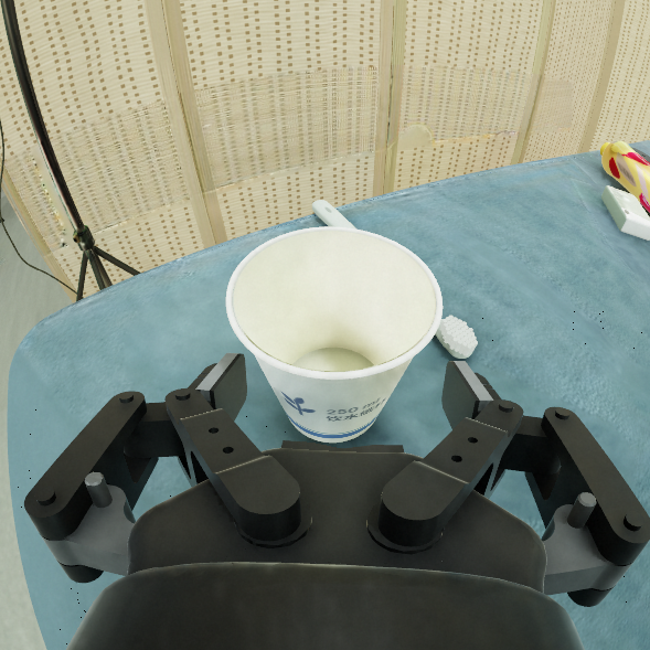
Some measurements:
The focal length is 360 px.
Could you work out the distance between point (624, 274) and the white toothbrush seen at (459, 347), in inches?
8.7
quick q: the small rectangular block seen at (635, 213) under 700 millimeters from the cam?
Yes.
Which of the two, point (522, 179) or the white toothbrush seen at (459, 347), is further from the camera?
point (522, 179)
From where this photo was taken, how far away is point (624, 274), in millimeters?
253
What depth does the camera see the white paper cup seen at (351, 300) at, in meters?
0.172
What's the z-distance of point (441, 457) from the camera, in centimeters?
7.1
